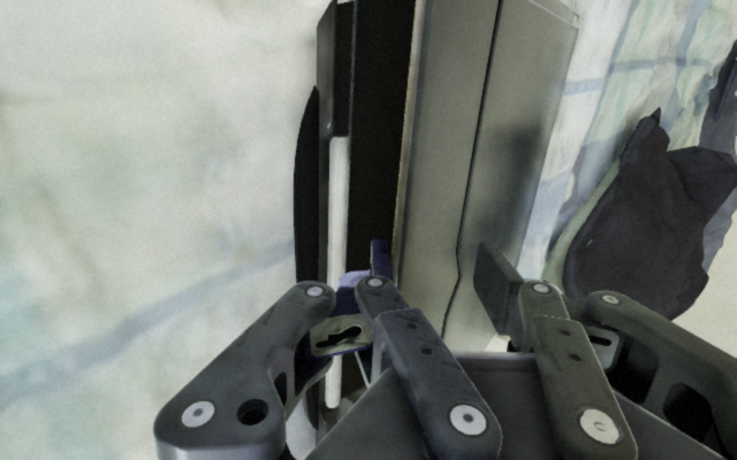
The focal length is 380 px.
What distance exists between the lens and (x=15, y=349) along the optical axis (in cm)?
10.7

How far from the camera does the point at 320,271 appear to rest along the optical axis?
18.8 centimetres

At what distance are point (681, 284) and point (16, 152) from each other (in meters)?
0.613

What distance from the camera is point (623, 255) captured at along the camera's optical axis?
441 millimetres

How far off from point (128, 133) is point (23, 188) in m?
0.029

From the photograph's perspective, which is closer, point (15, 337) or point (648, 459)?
point (648, 459)

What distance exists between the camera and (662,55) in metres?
0.493

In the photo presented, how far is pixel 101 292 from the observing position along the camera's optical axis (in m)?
0.122

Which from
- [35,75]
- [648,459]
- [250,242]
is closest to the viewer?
[648,459]

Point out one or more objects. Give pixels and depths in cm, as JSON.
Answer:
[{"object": "black clothing", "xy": [641, 255], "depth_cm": 44.6}, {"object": "green cloth", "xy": [551, 268], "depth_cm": 41.2}]

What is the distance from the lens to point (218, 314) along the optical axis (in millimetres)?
158

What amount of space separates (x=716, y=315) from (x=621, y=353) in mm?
1430

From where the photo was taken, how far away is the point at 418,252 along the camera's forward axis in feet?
0.535

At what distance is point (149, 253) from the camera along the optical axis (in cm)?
12.9

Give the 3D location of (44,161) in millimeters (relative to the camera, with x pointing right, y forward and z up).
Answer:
(-86, 102, 18)

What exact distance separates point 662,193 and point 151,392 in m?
0.571

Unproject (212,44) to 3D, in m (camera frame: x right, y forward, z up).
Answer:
(-0.049, 0.121, 0.059)

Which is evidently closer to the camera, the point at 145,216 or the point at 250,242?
the point at 145,216
